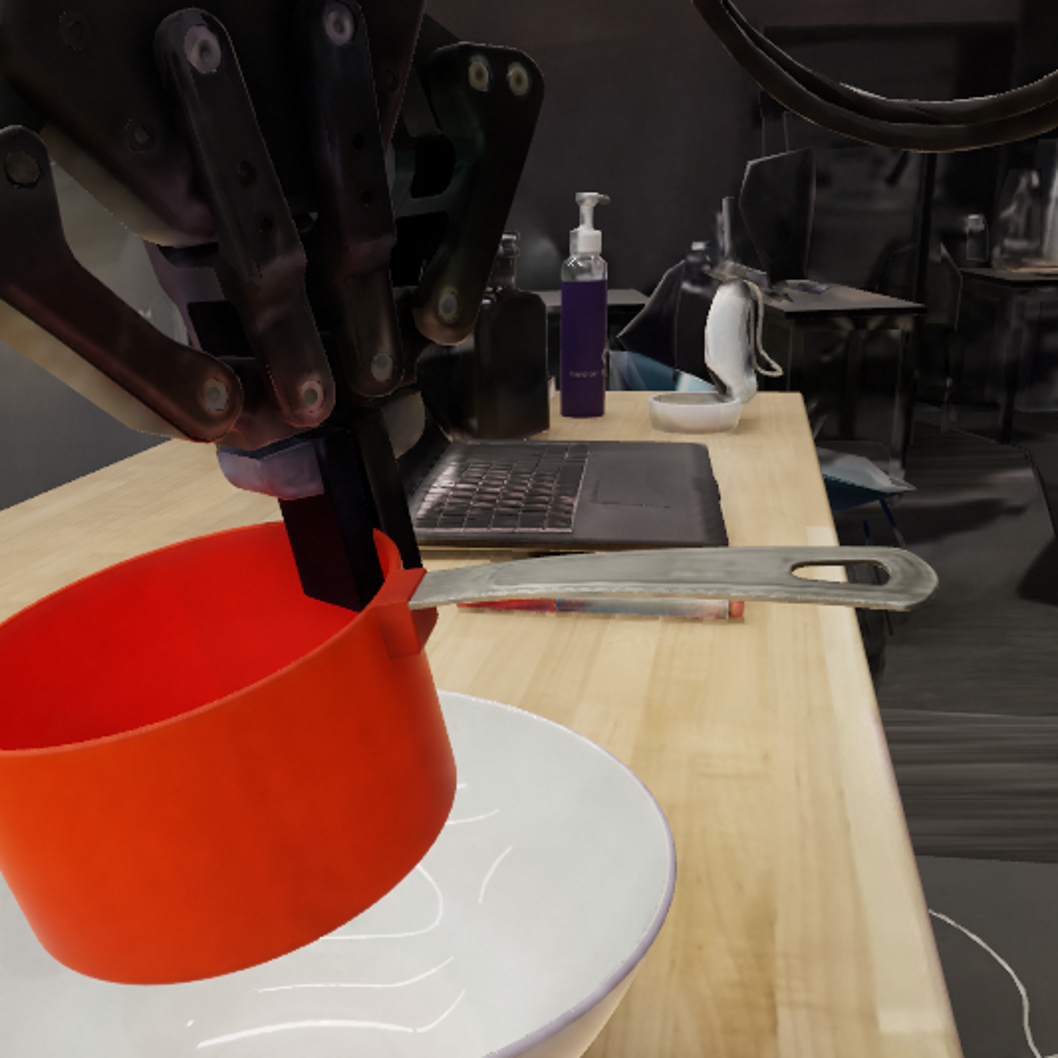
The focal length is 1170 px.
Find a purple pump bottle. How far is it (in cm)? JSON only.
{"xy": [574, 330], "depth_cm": 115.7}
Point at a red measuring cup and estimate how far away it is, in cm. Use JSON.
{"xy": [147, 711], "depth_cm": 25.6}
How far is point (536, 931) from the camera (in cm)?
29.3
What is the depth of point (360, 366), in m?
0.213
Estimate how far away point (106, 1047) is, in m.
0.282
